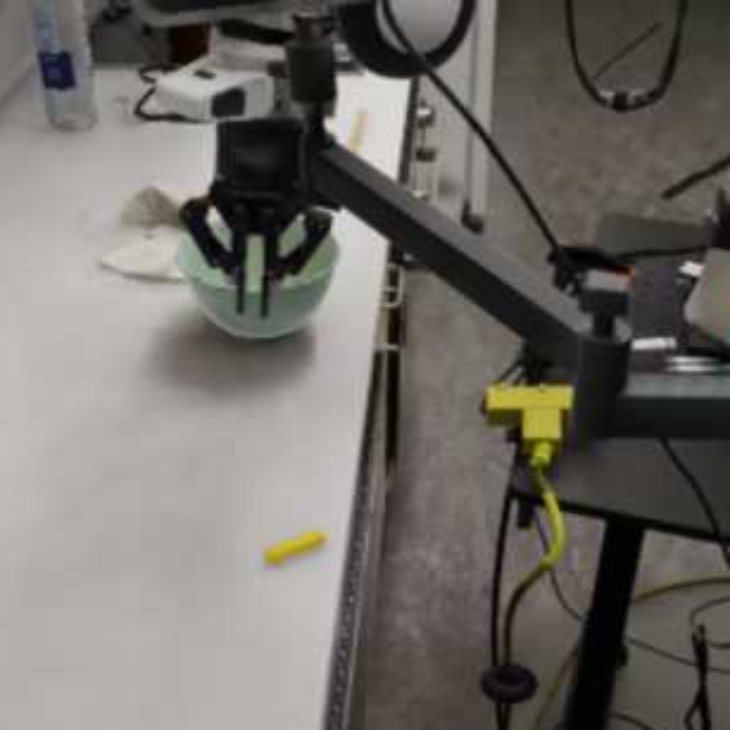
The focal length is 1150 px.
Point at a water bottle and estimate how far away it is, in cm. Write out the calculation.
Pixel: (63, 91)
Opposite edges: (38, 68), (92, 59)
Size in the image = sqrt((92 - 38)**2 + (68 - 59)**2) = 55 px
Real size ~ 7.4 cm
Distance from the camera = focal length * real size / size in the image = 1150 * 7.4 / 55 = 154.7 cm
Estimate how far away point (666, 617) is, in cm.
207.9
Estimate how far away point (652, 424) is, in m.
0.527
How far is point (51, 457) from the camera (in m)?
1.041
